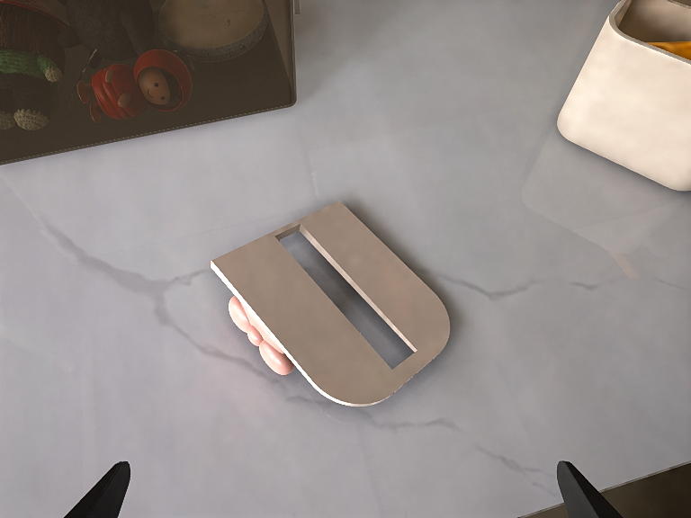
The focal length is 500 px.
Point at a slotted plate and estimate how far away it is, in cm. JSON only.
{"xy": [343, 361], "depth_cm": 30.4}
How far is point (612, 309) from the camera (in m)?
0.35
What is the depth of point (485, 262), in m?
0.37
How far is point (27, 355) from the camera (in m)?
0.34
